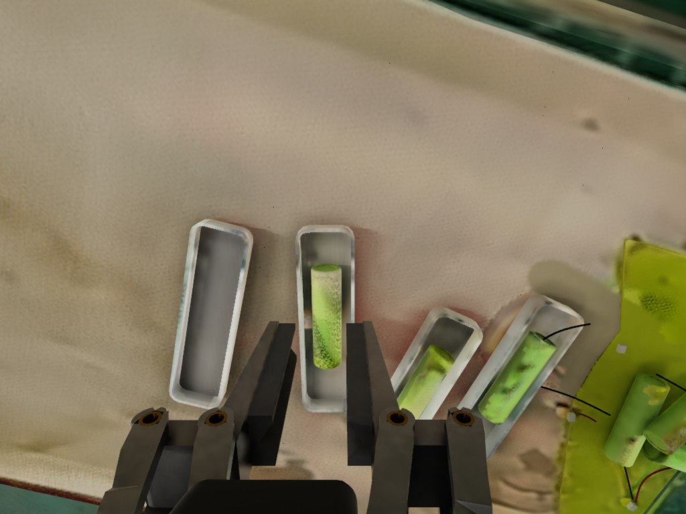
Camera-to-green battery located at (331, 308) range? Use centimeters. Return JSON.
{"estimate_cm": 18.9}
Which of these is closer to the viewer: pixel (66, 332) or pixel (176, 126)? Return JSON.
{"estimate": "pixel (176, 126)"}
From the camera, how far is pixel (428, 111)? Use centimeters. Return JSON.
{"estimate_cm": 18.0}
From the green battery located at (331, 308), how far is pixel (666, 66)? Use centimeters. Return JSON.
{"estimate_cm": 18.6}
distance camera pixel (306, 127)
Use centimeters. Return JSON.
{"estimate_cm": 18.2}
